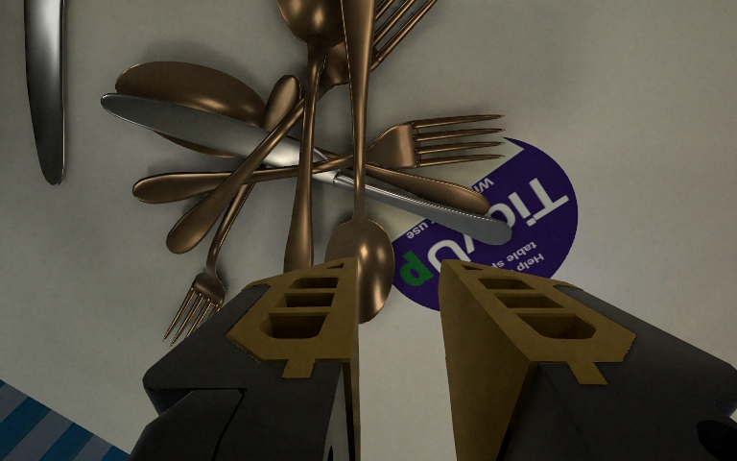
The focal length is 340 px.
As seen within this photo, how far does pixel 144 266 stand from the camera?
0.235m

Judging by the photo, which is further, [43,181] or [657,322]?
[657,322]

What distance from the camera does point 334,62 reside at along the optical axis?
0.552ft

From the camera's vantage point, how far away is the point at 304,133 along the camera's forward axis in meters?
0.167

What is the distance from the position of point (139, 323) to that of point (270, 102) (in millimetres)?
201

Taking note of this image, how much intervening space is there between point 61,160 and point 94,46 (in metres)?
0.070

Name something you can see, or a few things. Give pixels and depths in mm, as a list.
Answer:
- silver knife (205, 128): 170 mm
- copper spoon (370, 276): 225 mm
- copper fork (388, 149): 187 mm

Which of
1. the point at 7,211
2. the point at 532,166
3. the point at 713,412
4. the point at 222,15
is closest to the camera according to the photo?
the point at 713,412

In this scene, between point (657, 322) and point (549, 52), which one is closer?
point (549, 52)

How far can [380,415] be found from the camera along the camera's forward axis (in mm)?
297

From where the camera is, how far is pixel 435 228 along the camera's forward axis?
8.39 inches

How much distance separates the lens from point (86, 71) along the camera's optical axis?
0.591 ft

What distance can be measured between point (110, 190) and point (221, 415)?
0.229 meters

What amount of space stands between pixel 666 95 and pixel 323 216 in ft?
0.631

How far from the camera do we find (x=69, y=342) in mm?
271

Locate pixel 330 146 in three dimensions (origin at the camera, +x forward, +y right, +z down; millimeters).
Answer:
(193, -21, -47)

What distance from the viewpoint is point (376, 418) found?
0.299m

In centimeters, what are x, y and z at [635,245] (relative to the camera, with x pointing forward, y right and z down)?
(21.3, 16.6, 0.9)
